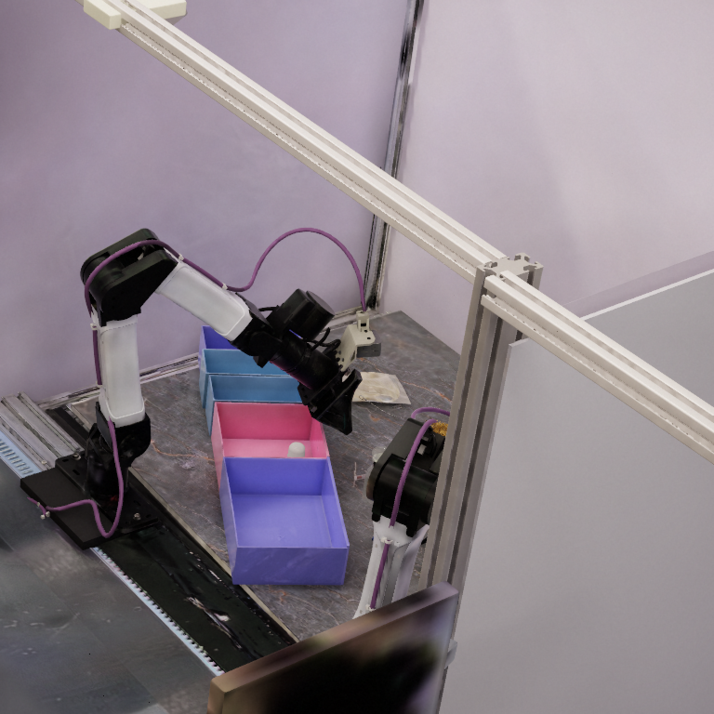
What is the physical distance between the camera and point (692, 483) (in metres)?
2.363

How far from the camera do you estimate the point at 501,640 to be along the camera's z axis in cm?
225.5

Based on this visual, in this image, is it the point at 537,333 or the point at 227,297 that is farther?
the point at 227,297

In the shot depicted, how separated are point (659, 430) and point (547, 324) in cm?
41.2

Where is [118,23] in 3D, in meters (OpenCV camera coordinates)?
(-0.267, -0.373, 2.351)

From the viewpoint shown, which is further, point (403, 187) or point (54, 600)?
point (54, 600)

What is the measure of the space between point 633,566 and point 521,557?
0.734 ft

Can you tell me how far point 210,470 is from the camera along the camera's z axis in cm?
333.3

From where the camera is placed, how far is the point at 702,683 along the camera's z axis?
2640 millimetres

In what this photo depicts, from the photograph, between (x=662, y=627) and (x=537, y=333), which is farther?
(x=662, y=627)

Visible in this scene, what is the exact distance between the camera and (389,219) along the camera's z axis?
2059 mm

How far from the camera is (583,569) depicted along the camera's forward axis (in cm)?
229.6

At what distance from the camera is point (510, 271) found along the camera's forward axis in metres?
1.956

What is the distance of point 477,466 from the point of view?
2065 millimetres

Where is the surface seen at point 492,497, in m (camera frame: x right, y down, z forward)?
(0.135, 0.141, 2.102)

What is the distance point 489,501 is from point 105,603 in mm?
1066

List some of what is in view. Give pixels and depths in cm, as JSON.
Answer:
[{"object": "light blue box", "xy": [277, 386], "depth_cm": 346.2}]

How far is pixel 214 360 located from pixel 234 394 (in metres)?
0.085
